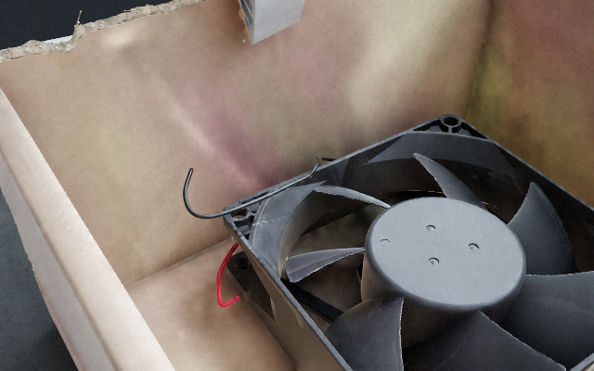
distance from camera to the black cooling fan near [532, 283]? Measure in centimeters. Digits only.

16.1

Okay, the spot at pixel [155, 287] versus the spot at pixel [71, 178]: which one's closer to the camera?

spot at pixel [71, 178]

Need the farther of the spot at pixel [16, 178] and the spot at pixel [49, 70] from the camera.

spot at pixel [49, 70]

